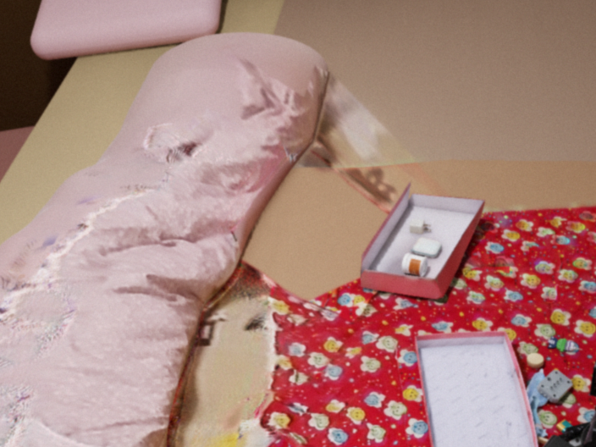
Query: Answer this for the image: the grey plastic block located at (547, 385) closer to the camera than the pink box located at (375, 267)?
Result: yes
Query: How far does the camera sit from pixel (96, 387)? Tell me briefly.
Result: 167 cm or so.
Query: In this picture, how far from the camera is the pale pink bedding located at (82, 345)? Answer in a sentence.
Result: It's roughly 171 cm from the lens.
Query: Which is farther from the spot the photo was taken from, pixel (68, 280) or pixel (359, 151)? Answer in a sentence.
Result: Pixel (359, 151) is the more distant one.
Query: Is the distance from the camera to pixel (337, 92) greater than the distance to pixel (130, 215)?
Result: yes
Query: distance camera pixel (127, 350)
Tell me briefly.
Result: Approximately 174 cm.
Query: I want to know how far pixel (21, 153) is from the camera. Tell me briefly.
Result: 261 cm from the camera.
Query: Roughly how far is the grey plastic block located at (547, 385) from pixel (96, 387) in the actual scene? Tell me briefly.
Result: Estimated: 83 cm.
